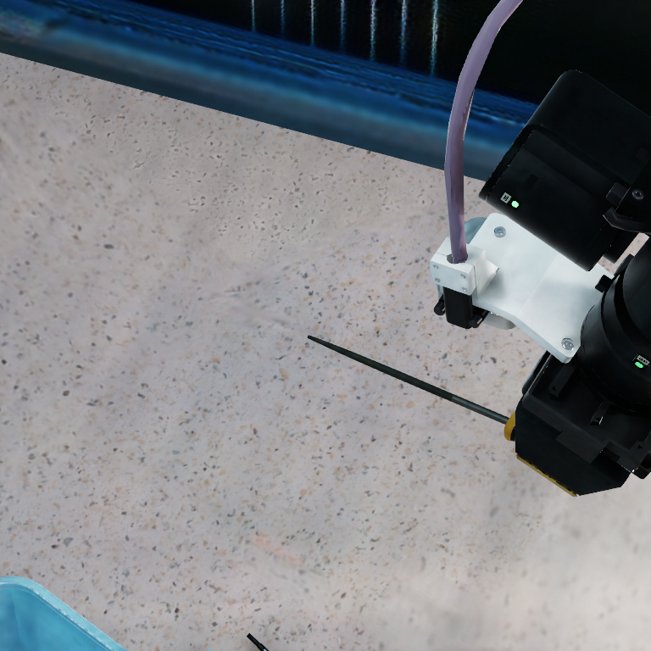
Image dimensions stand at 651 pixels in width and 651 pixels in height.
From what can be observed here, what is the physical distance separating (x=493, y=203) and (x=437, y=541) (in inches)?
10.06

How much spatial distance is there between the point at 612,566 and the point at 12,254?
14.68 inches

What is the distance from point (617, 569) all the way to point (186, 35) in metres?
0.45

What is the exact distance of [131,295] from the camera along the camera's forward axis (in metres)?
1.33

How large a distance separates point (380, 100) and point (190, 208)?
16.3 cm

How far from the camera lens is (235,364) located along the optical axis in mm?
1304

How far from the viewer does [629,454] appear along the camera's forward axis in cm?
108.7

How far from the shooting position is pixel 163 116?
1407 mm

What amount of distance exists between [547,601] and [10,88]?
17.64 inches

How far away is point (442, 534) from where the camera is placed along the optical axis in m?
1.24

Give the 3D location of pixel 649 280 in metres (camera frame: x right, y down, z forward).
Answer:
(0.136, -0.019, 1.031)

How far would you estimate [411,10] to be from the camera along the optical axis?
4.581 feet

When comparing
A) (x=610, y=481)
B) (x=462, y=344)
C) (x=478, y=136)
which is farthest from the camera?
(x=478, y=136)

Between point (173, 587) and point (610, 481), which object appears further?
point (173, 587)

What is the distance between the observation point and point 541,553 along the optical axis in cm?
123.4

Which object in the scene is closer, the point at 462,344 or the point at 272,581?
the point at 272,581

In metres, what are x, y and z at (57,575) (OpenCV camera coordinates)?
(-0.134, 0.125, 1.229)

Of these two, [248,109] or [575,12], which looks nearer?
[575,12]

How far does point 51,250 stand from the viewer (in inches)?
53.16

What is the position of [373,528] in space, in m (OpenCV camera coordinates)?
(0.024, 0.103, 1.244)

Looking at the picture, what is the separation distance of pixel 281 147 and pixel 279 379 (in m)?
0.16

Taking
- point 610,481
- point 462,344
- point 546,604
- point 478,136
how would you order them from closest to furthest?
point 610,481, point 546,604, point 462,344, point 478,136

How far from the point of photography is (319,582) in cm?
122.5
